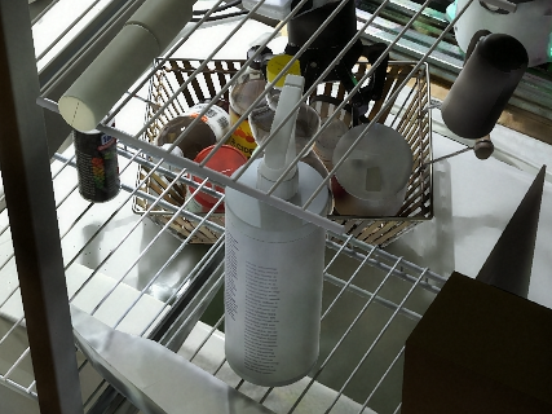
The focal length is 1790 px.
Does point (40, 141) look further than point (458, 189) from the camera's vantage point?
No

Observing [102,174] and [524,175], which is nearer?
[102,174]

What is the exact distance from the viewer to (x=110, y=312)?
5.976ft

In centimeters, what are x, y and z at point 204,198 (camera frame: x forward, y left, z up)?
(193.2, 7.7, 0.9)

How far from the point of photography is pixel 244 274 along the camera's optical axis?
1406mm

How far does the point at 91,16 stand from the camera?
229.2cm

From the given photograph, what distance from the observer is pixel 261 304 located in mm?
1424

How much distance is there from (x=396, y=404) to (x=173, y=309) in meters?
0.39

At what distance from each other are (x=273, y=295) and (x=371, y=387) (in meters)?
0.51

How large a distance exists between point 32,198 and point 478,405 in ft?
1.30

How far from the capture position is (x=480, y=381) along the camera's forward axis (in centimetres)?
97.5

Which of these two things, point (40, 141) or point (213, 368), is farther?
point (213, 368)

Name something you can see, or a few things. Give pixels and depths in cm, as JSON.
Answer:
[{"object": "basket", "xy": [369, 237], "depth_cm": 199.7}, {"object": "pale grey cylinder", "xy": [141, 40], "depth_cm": 118.8}]

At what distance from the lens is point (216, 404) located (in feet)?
4.78

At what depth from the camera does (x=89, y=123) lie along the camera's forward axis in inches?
45.59

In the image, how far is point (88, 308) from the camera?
1.84 m

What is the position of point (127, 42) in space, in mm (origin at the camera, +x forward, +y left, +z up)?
(1184, 99, 110)

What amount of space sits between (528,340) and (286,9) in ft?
2.90
